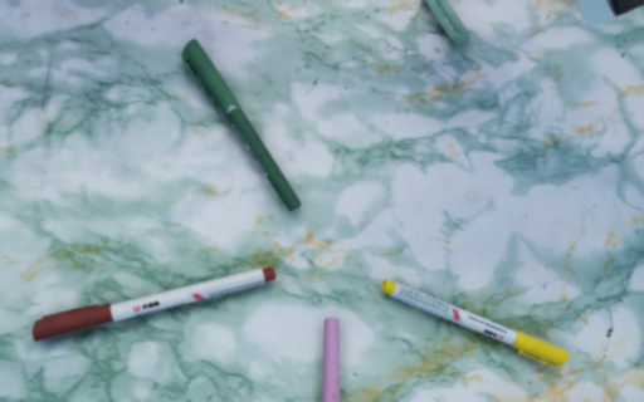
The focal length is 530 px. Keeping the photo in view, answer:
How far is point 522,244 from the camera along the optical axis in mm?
397

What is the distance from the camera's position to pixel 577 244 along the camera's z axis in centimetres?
40.8

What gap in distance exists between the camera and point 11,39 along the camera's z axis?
1.137 ft

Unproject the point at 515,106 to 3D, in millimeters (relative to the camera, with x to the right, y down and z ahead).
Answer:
(157, -77, 428)

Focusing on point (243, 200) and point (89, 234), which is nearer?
point (89, 234)

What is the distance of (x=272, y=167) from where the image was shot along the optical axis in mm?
353

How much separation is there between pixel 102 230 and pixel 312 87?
0.177 metres

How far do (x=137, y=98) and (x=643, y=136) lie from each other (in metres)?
0.413

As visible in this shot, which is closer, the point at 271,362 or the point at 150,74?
the point at 271,362

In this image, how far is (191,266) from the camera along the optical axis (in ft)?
1.102

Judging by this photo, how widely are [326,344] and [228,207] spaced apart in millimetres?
110

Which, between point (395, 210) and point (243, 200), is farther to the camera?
point (395, 210)

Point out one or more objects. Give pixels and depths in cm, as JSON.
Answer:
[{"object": "light green pen cap", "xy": [445, 18], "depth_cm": 41.9}, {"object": "brown pen cap", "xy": [43, 329], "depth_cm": 29.5}, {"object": "white pen", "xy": [211, 285], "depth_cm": 32.6}, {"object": "pink pen", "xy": [333, 358], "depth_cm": 33.1}, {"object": "yellow pen cap", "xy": [544, 347], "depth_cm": 36.5}, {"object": "dark green pen cap", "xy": [195, 57], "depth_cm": 35.9}]

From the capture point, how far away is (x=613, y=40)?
1.550 feet

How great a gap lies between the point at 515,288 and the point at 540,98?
162mm

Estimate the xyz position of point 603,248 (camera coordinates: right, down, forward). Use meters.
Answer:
(0.221, 0.037, 0.413)

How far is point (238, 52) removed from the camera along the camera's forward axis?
0.383m

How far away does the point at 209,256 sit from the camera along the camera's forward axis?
13.39 inches
